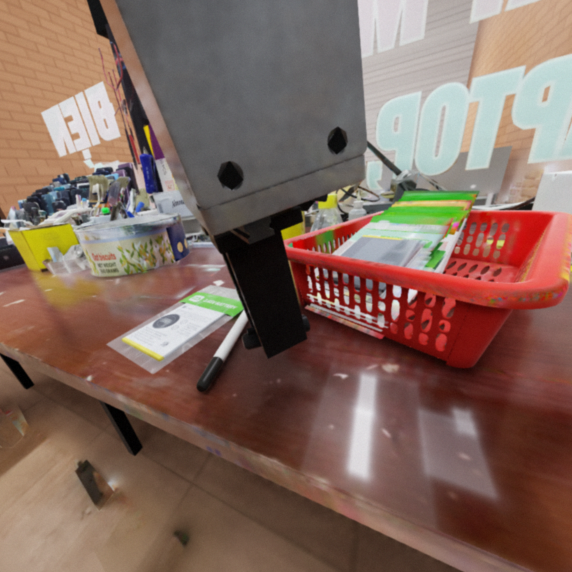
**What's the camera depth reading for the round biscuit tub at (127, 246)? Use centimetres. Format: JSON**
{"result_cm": 39.7}

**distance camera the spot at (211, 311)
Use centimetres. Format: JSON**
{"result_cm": 25.2}

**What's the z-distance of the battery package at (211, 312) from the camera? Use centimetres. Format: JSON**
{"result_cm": 25.0}

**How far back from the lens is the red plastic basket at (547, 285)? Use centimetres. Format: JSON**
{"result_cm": 12.2}

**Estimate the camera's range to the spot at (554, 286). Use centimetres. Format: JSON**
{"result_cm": 12.1}

